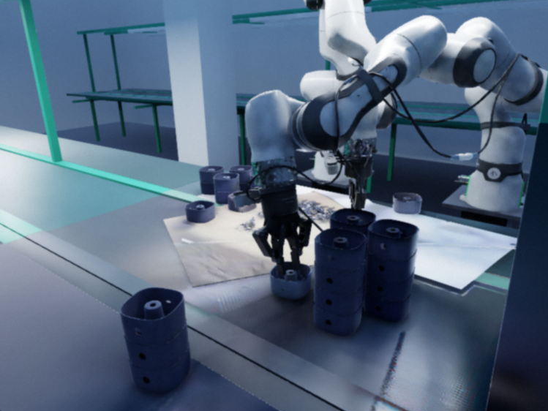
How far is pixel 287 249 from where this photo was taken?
105.6 centimetres

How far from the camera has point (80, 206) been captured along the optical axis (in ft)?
4.595

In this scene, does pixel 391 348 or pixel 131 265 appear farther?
pixel 131 265

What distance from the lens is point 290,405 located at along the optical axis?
578mm

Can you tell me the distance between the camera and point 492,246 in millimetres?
1034

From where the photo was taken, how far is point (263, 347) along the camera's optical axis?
2.264 ft

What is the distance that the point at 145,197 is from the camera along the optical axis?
1477 millimetres

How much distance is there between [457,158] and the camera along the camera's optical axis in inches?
34.50

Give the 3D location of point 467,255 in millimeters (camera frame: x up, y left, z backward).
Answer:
(-121, -464, -991)

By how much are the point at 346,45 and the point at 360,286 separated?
720mm

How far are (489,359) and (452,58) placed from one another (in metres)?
0.612

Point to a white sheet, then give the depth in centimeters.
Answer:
[454,262], 95.8 centimeters

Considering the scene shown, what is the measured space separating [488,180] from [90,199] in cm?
131.4

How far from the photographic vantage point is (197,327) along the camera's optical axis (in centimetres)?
74.3

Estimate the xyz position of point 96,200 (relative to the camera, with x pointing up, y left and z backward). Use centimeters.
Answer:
(1.7, 63.4, -145.6)

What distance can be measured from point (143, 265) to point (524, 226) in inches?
32.44

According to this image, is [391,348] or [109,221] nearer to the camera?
[391,348]

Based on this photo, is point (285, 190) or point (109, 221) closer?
point (285, 190)
